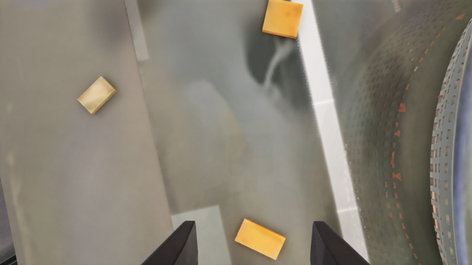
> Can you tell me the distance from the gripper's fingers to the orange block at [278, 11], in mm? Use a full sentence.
The gap between the jaw tips and the orange block at [278, 11] is about 118 mm.
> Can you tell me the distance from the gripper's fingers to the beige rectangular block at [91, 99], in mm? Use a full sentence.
The gap between the jaw tips and the beige rectangular block at [91, 99] is about 122 mm.
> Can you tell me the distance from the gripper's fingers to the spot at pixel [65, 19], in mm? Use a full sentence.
The gap between the jaw tips and the spot at pixel [65, 19] is about 154 mm.
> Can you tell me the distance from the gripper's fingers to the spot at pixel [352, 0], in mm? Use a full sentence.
The gap between the jaw tips and the spot at pixel [352, 0] is about 134 mm.
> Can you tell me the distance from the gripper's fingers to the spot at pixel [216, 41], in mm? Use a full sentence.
The gap between the jaw tips and the spot at pixel [216, 41] is about 112 mm.
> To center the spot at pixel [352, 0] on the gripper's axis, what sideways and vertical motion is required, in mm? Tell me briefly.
Shift 48 mm right and 45 mm up.
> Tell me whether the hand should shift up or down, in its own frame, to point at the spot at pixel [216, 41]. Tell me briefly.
It's up.
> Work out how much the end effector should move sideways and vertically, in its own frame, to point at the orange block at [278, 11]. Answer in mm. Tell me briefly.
Shift 12 mm right and 41 mm up.
